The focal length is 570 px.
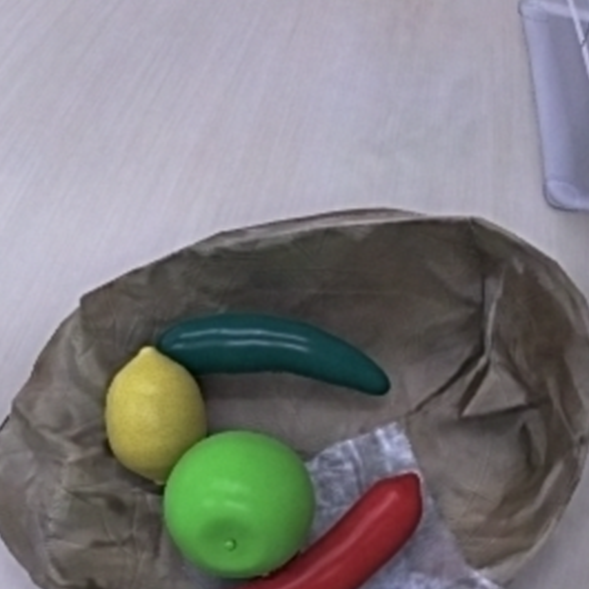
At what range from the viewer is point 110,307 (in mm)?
190

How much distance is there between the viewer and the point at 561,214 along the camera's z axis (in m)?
0.236

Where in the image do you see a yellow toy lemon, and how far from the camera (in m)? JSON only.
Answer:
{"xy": [143, 394], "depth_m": 0.166}

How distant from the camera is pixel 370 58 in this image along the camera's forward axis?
282mm

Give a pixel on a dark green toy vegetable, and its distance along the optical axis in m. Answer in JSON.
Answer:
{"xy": [261, 334], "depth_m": 0.186}

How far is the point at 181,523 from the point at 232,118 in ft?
0.624

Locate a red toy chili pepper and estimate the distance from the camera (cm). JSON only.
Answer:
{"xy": [321, 572], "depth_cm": 15.3}

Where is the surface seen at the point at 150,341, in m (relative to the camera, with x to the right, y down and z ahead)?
(-0.052, 0.017, 0.202)

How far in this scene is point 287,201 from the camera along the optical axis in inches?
9.55

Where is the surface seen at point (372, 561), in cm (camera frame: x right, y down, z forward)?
(2.5, 7.9, 15.7)

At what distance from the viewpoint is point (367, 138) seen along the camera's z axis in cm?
25.7

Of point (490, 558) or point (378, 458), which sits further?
point (378, 458)

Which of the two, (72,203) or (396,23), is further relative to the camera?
(396,23)

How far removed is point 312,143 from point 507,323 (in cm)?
13.1

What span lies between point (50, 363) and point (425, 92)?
215 mm

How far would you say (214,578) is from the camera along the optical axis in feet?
0.543

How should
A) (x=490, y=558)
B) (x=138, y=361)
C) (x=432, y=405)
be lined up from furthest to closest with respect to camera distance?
(x=432, y=405) > (x=138, y=361) > (x=490, y=558)

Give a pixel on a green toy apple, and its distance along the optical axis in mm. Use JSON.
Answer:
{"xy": [250, 487], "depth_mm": 145}

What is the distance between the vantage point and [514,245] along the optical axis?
15.4 cm

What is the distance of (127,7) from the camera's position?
0.314 m

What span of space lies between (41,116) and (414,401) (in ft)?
0.768
